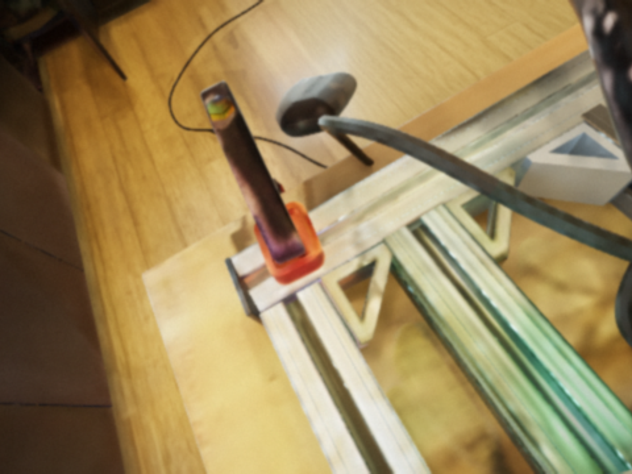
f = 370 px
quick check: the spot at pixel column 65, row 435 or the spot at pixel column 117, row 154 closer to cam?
spot at pixel column 65, row 435
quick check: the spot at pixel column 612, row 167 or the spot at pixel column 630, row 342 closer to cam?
spot at pixel column 630, row 342
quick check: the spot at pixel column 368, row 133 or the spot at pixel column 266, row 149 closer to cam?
spot at pixel column 368, row 133
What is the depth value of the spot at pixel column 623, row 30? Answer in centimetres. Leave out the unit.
14.0
